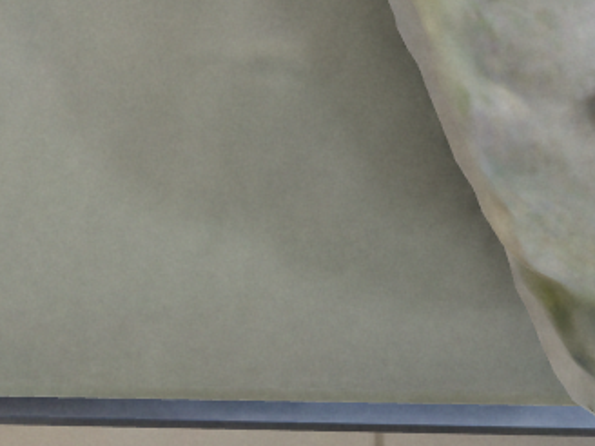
<question>Camera-to-point <583, 341> range?</question>
<answer>13.8 centimeters</answer>
<question>Is point <249, 240> at less than 8 centimeters from the camera? True or false?</question>
<answer>false</answer>
<question>Any idea how far point <193, 28> is from point <305, 289>?</question>
<answer>2.8 centimeters</answer>
<question>How far apart, point to point, are point <164, 40> and point <583, 341>?</question>
<answer>5.3 centimeters</answer>
<question>How far back from the lens is point <164, 40>?</question>
<answer>17.1 centimeters</answer>
<question>Could you estimate how far point <193, 28> is from the camera?</question>
<answer>17.0 centimeters</answer>
